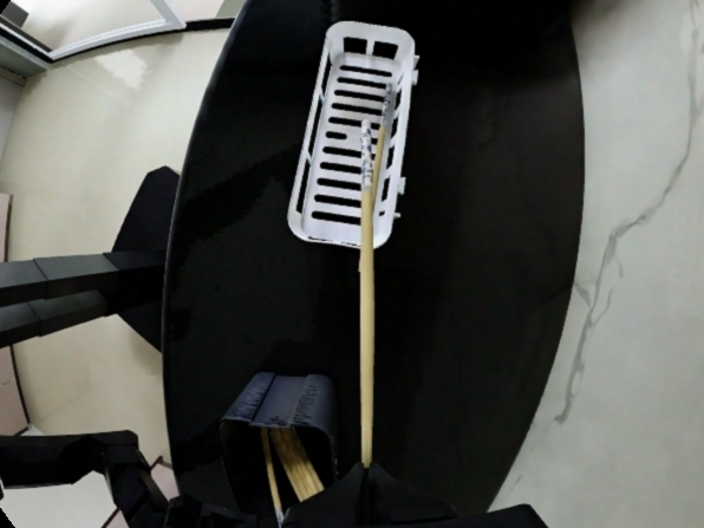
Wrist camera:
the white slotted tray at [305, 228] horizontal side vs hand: left
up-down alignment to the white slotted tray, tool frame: 6.2 inches up
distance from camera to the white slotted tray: 13.1 inches
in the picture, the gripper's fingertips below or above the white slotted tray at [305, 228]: below
